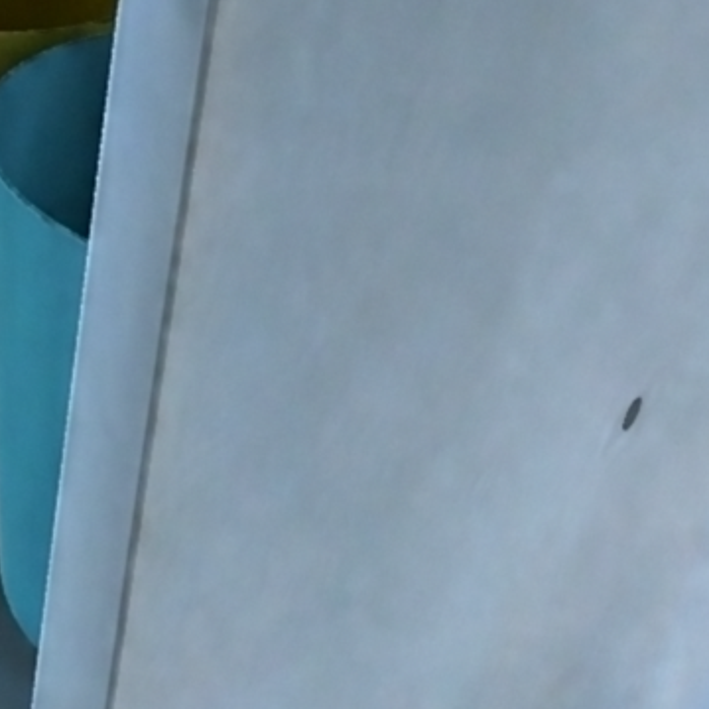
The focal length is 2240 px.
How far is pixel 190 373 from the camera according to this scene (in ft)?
0.639

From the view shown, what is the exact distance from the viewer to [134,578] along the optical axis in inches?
7.98

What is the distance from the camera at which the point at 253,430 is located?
21.2 cm

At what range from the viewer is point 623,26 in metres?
0.253

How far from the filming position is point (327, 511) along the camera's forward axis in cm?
23.7

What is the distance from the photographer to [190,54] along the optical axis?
0.175 meters

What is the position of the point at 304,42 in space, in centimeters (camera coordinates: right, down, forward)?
(-0.4, -2.6, 18.7)

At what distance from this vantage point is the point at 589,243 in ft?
0.902

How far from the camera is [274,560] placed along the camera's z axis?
23.0cm

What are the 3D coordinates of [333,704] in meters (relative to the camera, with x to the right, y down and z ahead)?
(-0.002, 0.041, 0.265)

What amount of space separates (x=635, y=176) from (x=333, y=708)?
0.247 ft

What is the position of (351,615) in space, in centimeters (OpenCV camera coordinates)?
(0.0, 3.0, 25.7)

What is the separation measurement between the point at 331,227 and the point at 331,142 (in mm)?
10

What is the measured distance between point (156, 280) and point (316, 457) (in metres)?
0.047

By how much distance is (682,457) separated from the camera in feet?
1.185
